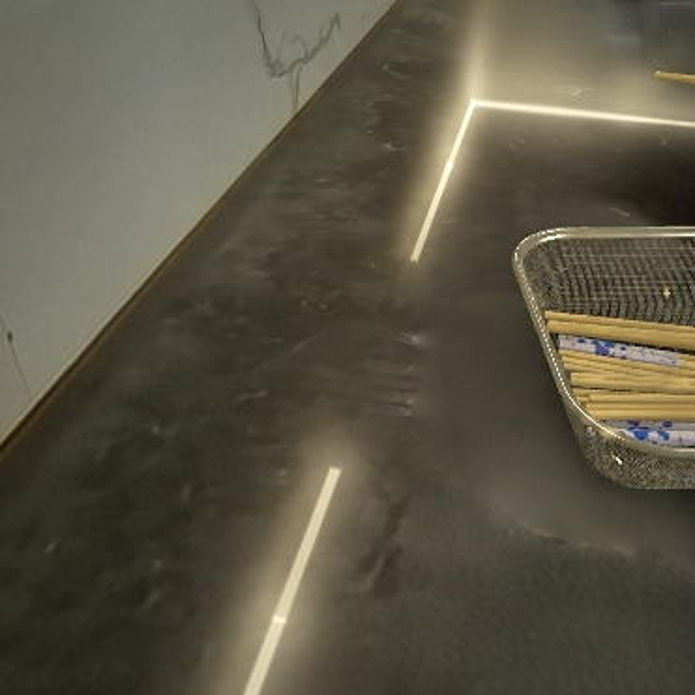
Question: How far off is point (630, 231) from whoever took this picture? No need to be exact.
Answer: Approximately 48 centimetres

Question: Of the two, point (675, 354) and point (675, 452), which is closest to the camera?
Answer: Point (675, 452)

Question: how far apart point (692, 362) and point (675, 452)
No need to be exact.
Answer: Approximately 16 centimetres

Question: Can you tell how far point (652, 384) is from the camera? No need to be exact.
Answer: Approximately 43 centimetres

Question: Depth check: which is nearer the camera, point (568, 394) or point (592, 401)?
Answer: Point (568, 394)

